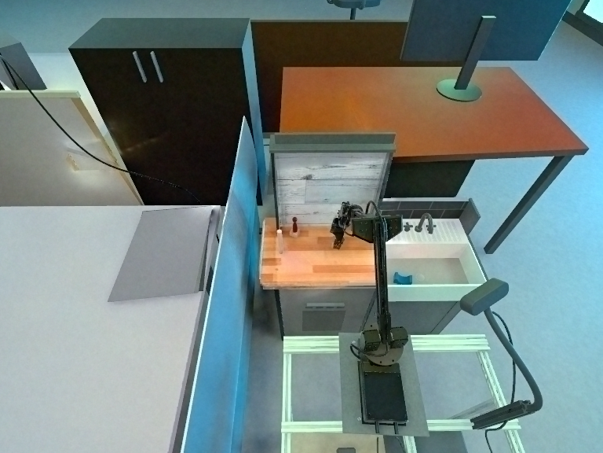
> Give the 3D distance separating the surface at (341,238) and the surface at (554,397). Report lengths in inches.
Around 45.3 in
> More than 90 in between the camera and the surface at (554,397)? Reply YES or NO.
NO
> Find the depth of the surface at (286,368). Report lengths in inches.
Around 31.8 in
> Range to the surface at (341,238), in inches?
Around 40.3 in
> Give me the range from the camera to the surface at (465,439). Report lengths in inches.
Around 46.9 in
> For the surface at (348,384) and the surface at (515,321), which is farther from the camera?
The surface at (515,321)
